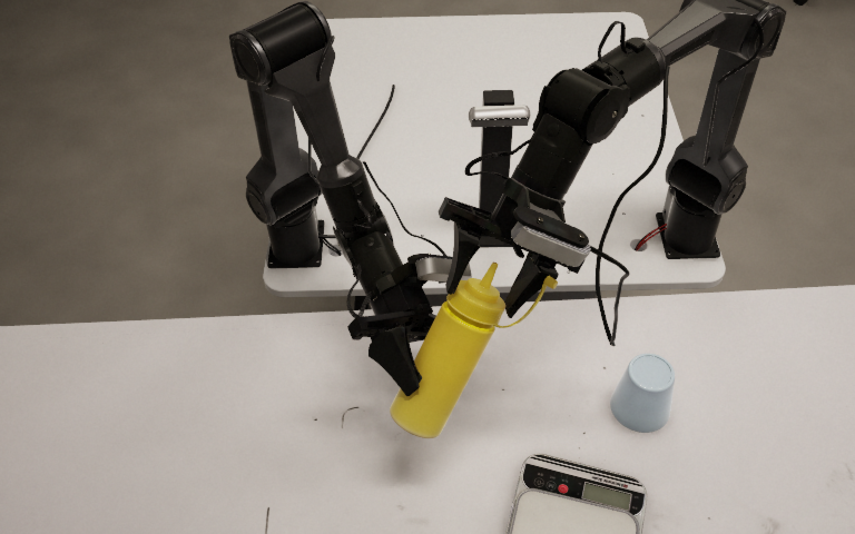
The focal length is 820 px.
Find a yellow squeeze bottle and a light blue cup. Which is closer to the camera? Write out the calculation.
Yellow squeeze bottle: at (455, 347), depth ≈ 86.7 cm
Light blue cup: at (631, 409), depth ≈ 100.9 cm
Depths: 86.7 < 100.9
Closer: yellow squeeze bottle
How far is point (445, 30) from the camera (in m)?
1.637
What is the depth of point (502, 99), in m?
1.069
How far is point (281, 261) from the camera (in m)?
1.230
